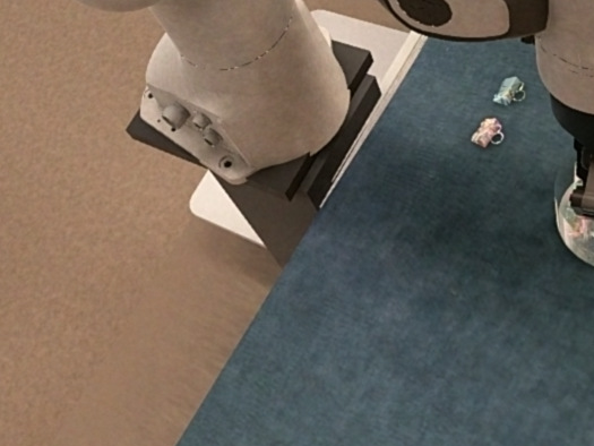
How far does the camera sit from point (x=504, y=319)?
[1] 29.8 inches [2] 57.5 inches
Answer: 1
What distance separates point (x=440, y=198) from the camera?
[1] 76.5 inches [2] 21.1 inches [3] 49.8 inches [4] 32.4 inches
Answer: 4
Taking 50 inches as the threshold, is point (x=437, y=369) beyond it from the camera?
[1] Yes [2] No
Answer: 2
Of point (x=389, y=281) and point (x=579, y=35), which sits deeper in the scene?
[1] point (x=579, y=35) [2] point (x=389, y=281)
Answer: 2
